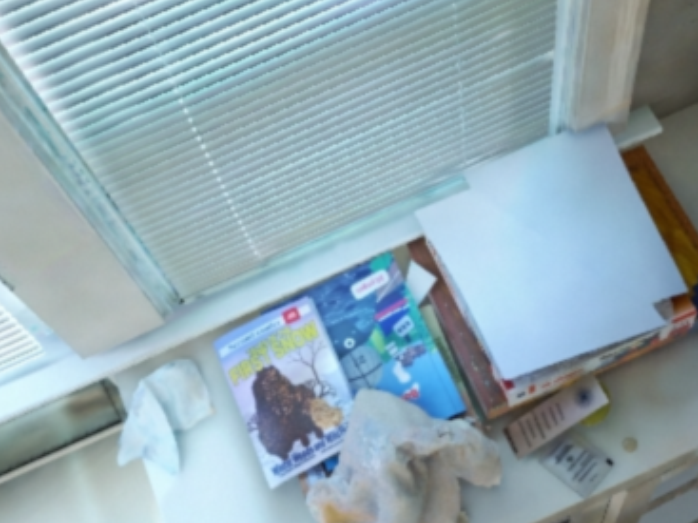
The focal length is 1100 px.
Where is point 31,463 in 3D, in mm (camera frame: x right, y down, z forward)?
(-516, 328, 1773)

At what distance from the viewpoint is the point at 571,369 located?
4.617 ft

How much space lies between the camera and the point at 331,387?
4.820 feet

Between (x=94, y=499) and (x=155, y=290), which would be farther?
(x=94, y=499)

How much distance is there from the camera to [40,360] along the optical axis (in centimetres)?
154.6

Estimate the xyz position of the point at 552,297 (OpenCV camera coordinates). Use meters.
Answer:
(0.265, 0.047, 1.426)

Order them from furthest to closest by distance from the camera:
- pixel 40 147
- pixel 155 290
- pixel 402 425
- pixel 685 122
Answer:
pixel 685 122 → pixel 155 290 → pixel 402 425 → pixel 40 147

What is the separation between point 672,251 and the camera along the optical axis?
1509mm

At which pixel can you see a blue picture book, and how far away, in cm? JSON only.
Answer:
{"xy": [396, 352], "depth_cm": 148.7}

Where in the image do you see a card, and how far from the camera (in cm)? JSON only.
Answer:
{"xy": [592, 398], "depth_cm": 141.8}

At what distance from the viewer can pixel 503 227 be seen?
58.19 inches

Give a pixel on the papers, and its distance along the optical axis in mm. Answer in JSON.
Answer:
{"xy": [535, 267], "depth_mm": 1447}

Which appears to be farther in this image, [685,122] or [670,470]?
[685,122]

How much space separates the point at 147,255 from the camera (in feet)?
4.685

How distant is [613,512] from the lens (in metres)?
1.693

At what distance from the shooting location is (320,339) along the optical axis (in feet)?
4.921

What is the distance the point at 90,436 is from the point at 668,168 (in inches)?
39.31

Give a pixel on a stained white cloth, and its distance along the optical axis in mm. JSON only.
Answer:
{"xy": [426, 459], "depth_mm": 1417}

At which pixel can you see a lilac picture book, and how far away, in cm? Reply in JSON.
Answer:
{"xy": [299, 368], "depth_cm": 149.0}

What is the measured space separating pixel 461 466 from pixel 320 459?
7.25 inches

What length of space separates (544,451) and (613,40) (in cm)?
54.1

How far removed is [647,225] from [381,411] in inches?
16.95
